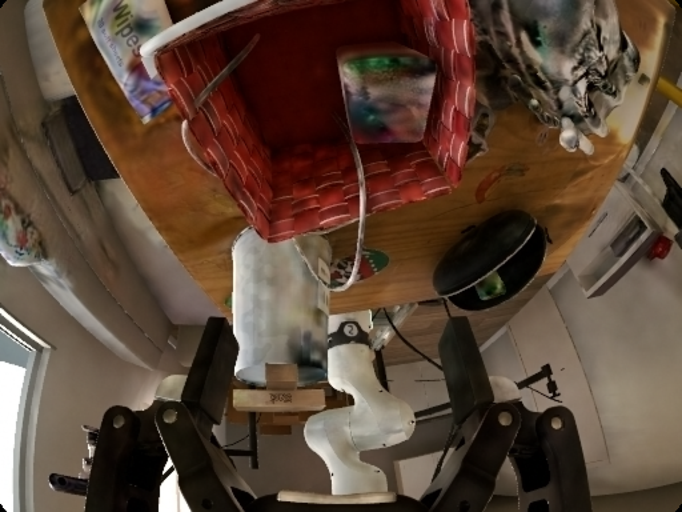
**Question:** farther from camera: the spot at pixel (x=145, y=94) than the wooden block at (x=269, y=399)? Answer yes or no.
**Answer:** no

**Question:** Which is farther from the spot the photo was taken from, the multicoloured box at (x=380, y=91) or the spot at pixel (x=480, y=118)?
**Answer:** The spot at pixel (x=480, y=118) lies farther out.

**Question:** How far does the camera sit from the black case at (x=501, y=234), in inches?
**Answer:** It's 11.2 inches away.

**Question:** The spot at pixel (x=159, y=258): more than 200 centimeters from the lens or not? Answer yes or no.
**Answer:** no

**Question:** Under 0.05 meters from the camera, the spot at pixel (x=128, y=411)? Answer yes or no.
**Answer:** no

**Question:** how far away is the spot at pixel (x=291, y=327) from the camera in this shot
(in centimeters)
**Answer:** The camera is 22.4 centimeters from the spot at pixel (x=291, y=327).

